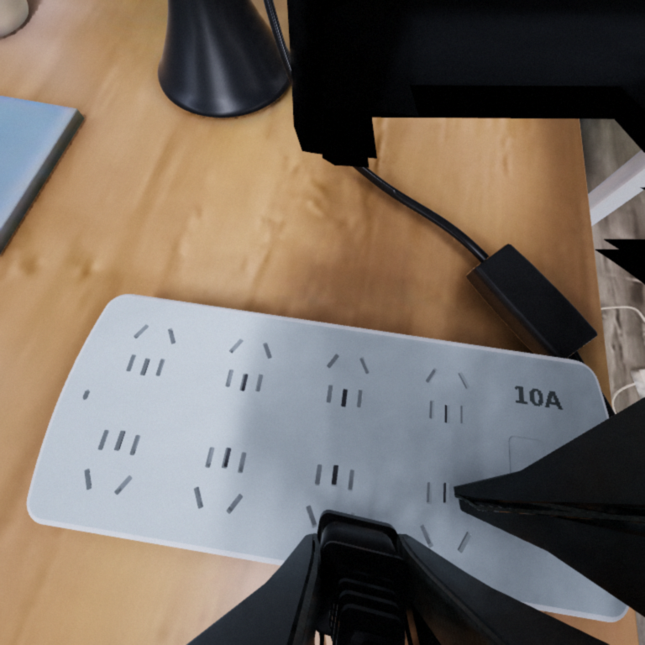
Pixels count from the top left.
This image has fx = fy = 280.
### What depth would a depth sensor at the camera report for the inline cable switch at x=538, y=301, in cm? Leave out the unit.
14.5

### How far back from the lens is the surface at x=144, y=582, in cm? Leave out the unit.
12.2

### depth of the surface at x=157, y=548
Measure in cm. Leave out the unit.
12.6

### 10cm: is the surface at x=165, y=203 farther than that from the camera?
Yes.

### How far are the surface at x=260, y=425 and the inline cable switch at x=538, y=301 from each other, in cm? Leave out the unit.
14.8

